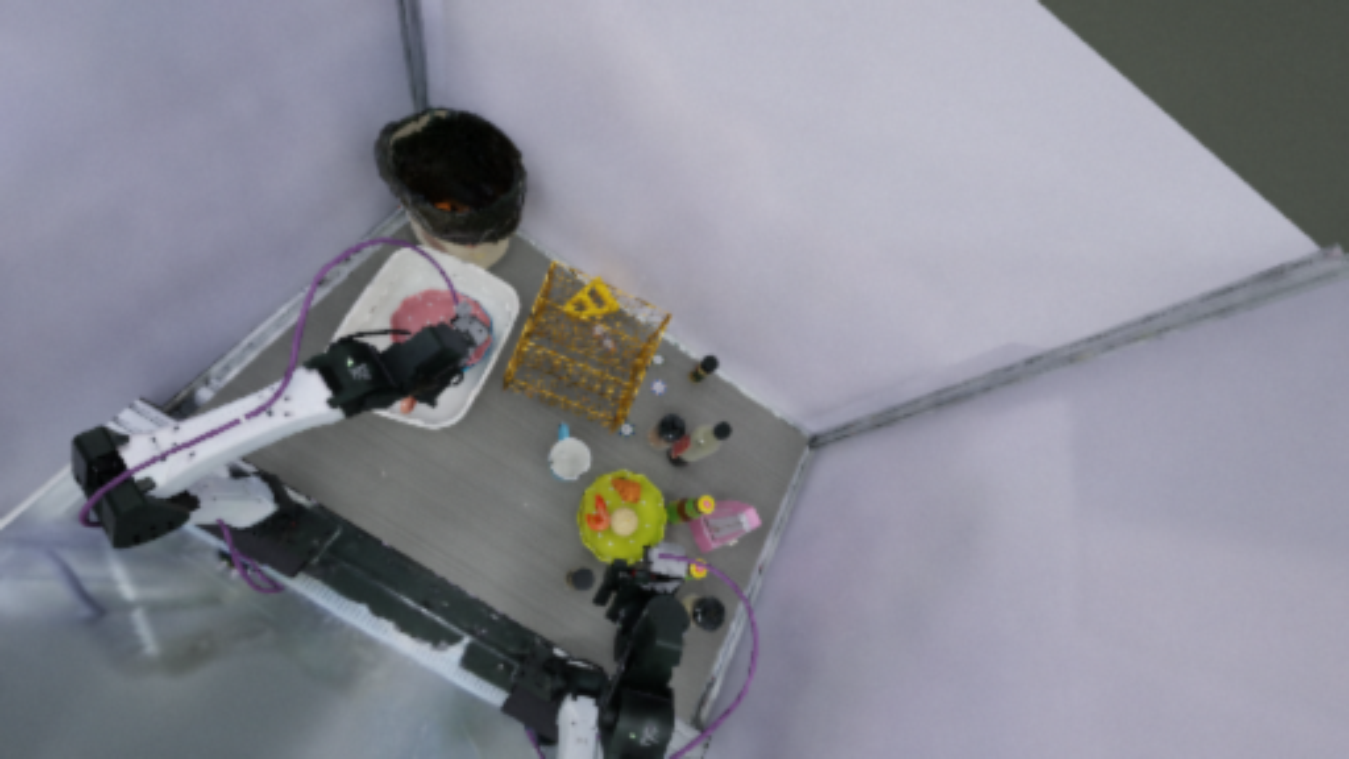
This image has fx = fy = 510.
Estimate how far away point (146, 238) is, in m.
0.733
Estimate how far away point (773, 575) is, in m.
1.203
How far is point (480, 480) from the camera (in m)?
1.044
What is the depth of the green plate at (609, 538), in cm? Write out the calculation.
Actual span: about 18.9 cm
Edges: (590, 548), (653, 485)
Apparent span = sqrt((653 - 590)^2 + (548 - 485)^2) = 89 px
Distance = focal length * actual span / apparent span = 510 * 18.9 / 89 = 108.3 cm
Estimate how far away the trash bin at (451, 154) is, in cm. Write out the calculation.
Actual span: about 25.2 cm
Edges: (408, 213), (515, 146)
Apparent span = sqrt((515 - 408)^2 + (213 - 146)^2) = 126 px
Distance = focal length * actual span / apparent span = 510 * 25.2 / 126 = 102.0 cm
